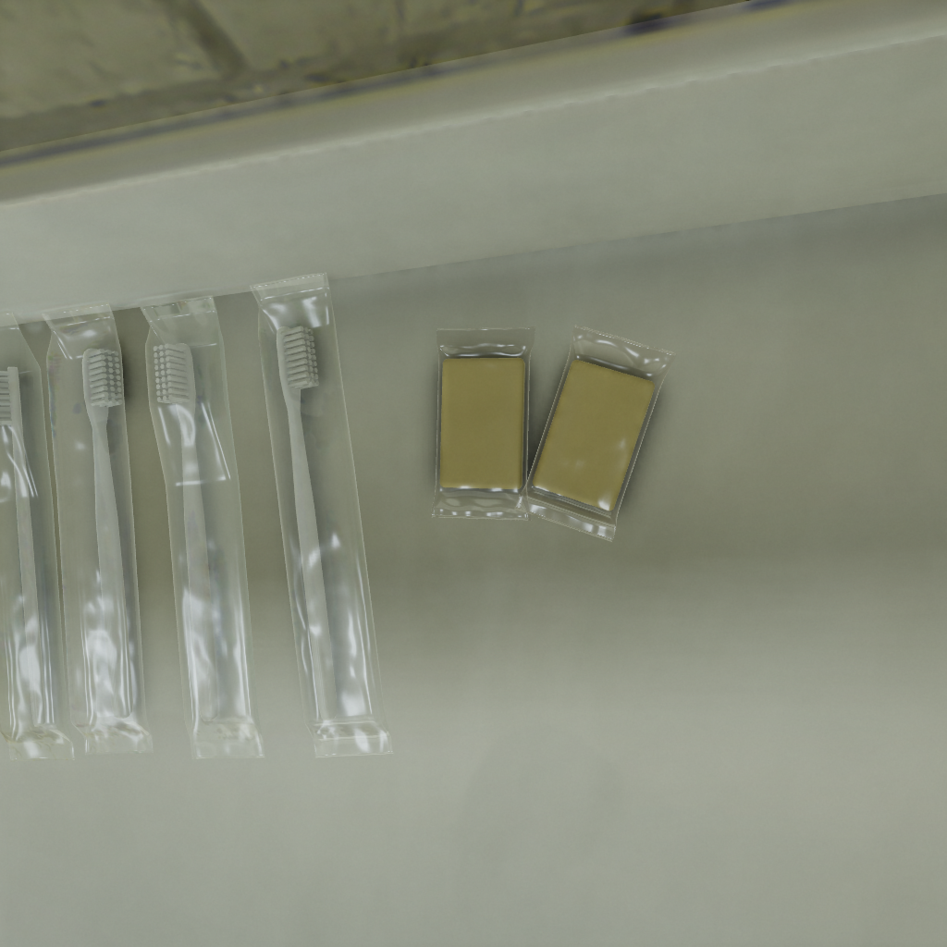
[request] What size is the clear toothbrush packet at pixel x=317, y=607 along its longest edge? (Unit: centimeters)
[reply] 20.7
[request] Find the depth of the plastic packet at pixel x=576, y=448. (Unit: centimeters)
[reply] 24.5
[request] I'm curious how wide the beige soap packet at pixel x=501, y=362 is. (Unit: centimeters)
[reply] 3.7
[request] How wide should I open the fingers to get around the clear toothbrush packet at pixel x=317, y=607? (Unit: centimeters)
[reply] 3.4
[request] What's the depth of the clear toothbrush packet at pixel x=317, y=607 in this frame? (Unit: centimeters)
[reply] 26.1
[request] How long would the beige soap packet at pixel x=501, y=362 be if I held it up to a ruler? (Unit: centimeters)
[reply] 7.9
[request] Longest visible extent of the plastic packet at pixel x=576, y=448? (Unit: centimeters)
[reply] 7.8
[request] Find the distance between the beige soap packet at pixel x=501, y=362 and the camera. (Unit: centimeters)
[reply] 25.1
